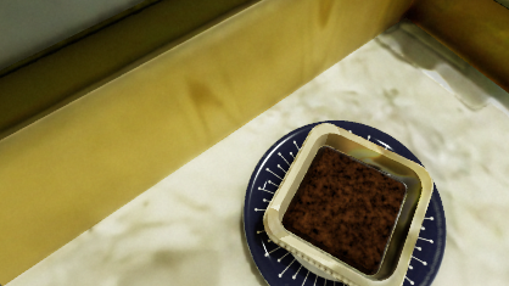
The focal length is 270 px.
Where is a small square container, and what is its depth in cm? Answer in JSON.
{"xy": [341, 181], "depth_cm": 19.0}
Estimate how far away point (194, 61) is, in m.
0.16
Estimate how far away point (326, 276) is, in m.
0.19
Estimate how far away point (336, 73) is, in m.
0.28
